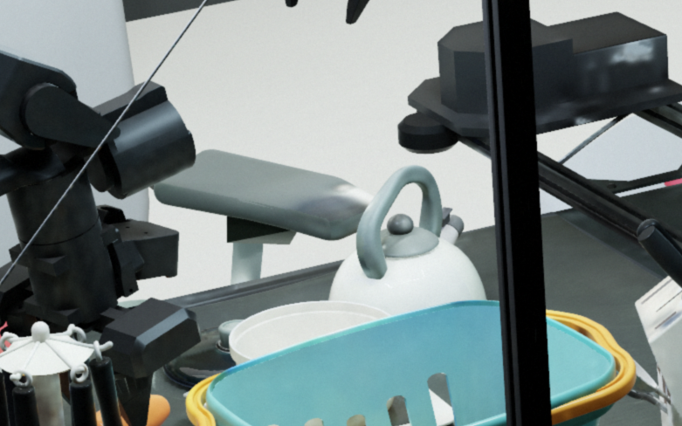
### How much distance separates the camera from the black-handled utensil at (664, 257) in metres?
2.10 metres

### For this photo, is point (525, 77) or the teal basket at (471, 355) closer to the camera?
Point (525, 77)

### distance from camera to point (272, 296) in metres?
2.53 metres

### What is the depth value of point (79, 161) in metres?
2.16 metres

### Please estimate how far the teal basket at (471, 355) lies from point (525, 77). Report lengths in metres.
0.43 metres

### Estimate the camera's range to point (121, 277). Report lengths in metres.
2.20 metres

